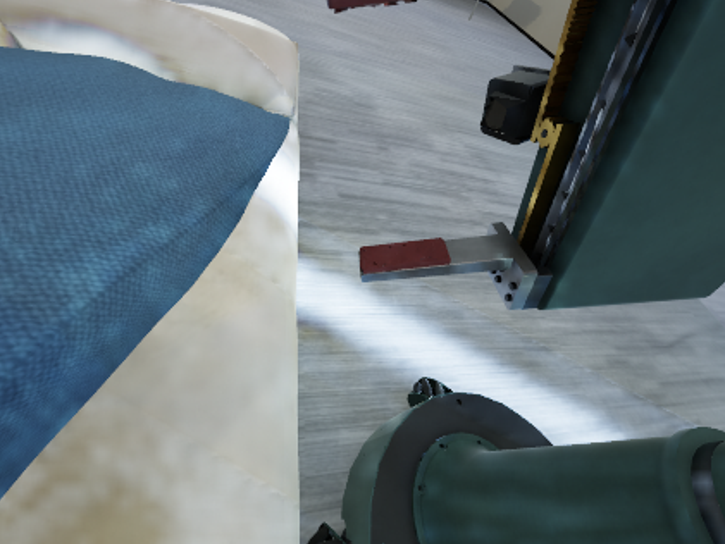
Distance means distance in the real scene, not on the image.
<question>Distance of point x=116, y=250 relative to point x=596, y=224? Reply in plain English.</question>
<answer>I'd say 0.166 metres.</answer>
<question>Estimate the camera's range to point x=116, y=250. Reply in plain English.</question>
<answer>Maybe 0.098 metres.</answer>
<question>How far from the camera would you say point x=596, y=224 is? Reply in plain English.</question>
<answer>That's 0.105 metres.</answer>
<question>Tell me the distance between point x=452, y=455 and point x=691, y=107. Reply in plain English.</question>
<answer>About 0.624 metres.</answer>
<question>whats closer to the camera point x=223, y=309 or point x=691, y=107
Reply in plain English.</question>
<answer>Point x=691, y=107.</answer>
